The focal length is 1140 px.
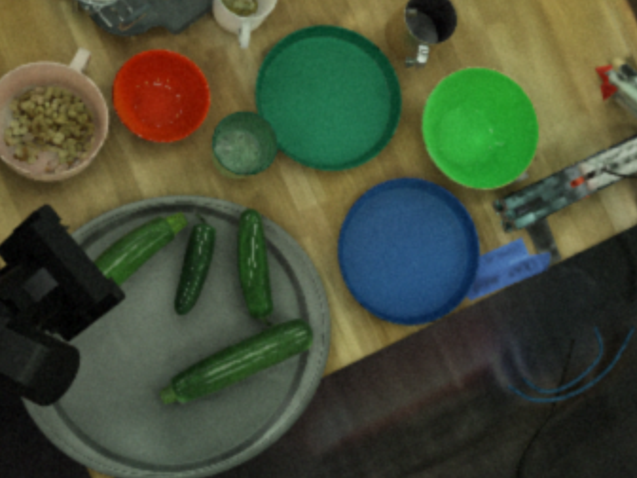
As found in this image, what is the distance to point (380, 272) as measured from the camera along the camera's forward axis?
1.434 meters

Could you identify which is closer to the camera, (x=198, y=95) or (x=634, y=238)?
(x=198, y=95)

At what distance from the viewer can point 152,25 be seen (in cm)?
137.8

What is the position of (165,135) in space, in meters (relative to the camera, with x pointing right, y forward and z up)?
(-0.178, 1.380, 0.123)

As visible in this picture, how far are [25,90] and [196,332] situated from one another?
34.1cm

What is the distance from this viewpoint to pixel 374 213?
56.69 inches

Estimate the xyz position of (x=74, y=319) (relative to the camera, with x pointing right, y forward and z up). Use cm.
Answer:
(-23.5, 116.5, -7.8)

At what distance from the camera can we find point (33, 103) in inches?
53.18

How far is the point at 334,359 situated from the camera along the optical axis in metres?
1.414

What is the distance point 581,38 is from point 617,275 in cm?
86.9

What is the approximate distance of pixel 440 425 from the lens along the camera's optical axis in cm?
217.5

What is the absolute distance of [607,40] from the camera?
1.534 meters

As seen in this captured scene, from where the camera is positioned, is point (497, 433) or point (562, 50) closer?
point (562, 50)

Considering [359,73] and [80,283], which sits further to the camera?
[359,73]

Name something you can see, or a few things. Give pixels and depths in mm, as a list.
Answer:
- green plate (323, 126): 1437 mm
- blue plate (416, 228): 1449 mm
- bright green bowl (491, 114): 1477 mm
- long green vegetable (118, 253): 1334 mm
- red bowl (160, 86): 1402 mm

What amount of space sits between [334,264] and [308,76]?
238 millimetres

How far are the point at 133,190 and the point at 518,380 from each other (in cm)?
108.0

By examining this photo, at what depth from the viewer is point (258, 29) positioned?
4.711ft
